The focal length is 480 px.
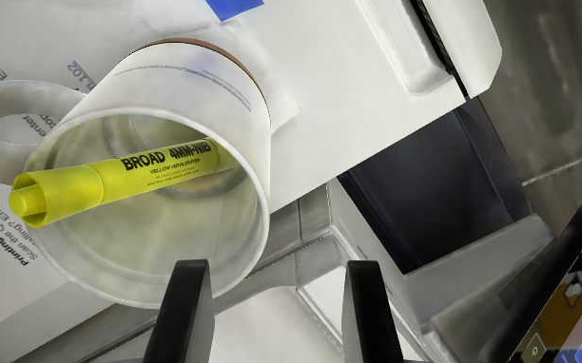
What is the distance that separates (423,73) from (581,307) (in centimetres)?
21.2

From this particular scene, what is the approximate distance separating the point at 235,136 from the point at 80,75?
0.141m

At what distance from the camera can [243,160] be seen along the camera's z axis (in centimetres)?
16.0

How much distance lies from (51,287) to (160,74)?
0.225 m

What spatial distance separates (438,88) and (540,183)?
4.568 ft

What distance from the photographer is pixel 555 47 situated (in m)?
1.265

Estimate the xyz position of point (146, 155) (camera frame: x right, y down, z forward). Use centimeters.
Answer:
(-6.0, -1.1, 19.6)

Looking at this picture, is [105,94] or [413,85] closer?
[105,94]

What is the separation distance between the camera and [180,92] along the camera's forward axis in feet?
0.549

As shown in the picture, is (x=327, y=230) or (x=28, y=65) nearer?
(x=28, y=65)

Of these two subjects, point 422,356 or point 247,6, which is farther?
point 422,356

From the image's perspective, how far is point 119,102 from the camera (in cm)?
15.3

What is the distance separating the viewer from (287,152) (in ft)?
0.941

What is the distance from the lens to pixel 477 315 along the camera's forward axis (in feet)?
1.252

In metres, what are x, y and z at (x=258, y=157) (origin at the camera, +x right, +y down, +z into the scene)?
(-0.012, -0.009, 0.176)

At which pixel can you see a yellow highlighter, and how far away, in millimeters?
[143,178], 189 millimeters

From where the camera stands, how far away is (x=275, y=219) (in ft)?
1.117

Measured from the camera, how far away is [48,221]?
15.6cm
